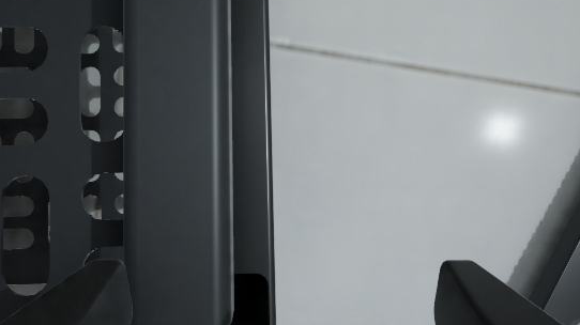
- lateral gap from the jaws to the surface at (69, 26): left by 5.4 centimeters
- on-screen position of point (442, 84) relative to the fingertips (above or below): above
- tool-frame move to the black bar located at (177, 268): left by 2.2 centimeters, down by 1.6 centimeters and forward by 2.6 centimeters
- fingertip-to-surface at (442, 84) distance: 32.7 centimeters
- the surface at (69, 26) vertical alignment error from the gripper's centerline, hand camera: up by 2.3 centimeters
